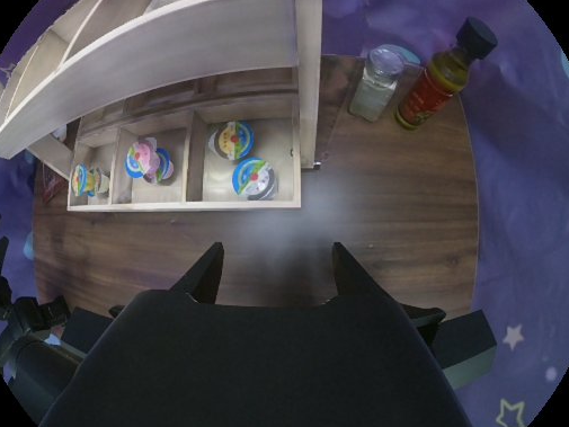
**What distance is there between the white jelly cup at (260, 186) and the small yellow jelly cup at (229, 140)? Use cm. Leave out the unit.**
7.0

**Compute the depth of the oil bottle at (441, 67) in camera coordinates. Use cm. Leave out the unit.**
14.4

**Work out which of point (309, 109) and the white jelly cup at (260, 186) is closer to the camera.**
point (309, 109)

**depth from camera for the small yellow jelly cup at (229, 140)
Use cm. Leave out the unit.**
25.2

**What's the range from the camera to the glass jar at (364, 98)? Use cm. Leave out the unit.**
23.0

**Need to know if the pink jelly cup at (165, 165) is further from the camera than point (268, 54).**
Yes

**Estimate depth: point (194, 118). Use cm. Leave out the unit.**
24.9

